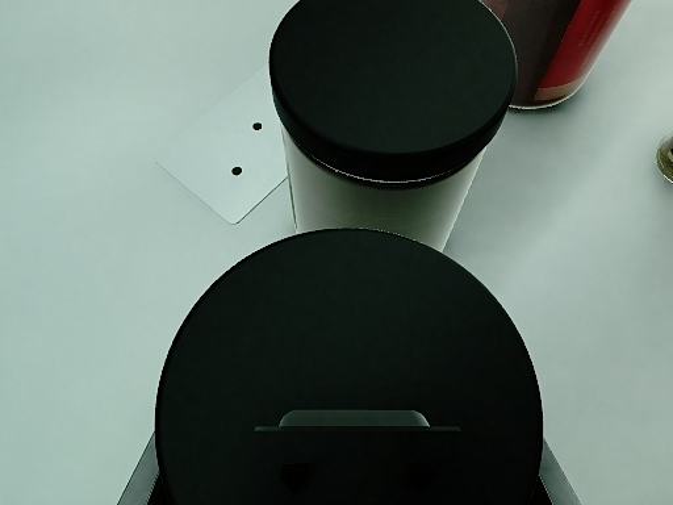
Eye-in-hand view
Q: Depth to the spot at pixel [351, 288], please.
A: 130mm
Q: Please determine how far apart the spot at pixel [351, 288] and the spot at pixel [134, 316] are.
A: 178mm
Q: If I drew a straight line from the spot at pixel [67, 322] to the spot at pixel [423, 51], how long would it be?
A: 212mm
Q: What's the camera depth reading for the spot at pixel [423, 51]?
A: 186mm
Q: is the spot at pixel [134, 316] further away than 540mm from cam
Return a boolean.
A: False
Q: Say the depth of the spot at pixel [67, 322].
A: 271mm
